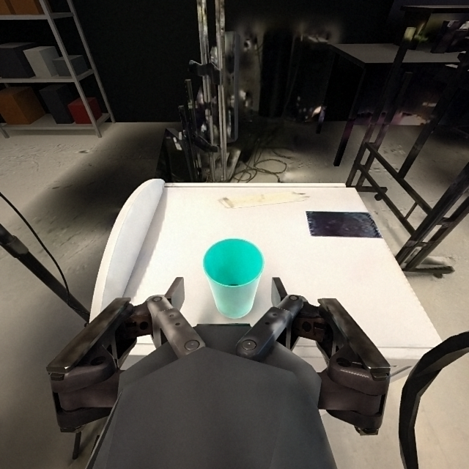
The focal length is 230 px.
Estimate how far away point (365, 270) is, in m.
0.26
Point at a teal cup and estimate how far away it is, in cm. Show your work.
Pixel: (239, 256)
Edges: (219, 311), (240, 238)
Apparent size = sqrt((240 - 219)^2 + (311 - 238)^2) = 76 px
True size ≈ 7.3 cm
Depth = focal length * true size / apparent size = 230 * 7.3 / 76 = 22.1 cm
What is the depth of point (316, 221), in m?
0.31
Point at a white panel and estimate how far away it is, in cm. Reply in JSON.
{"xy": [117, 271], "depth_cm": 22.9}
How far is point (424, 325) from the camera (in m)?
0.22
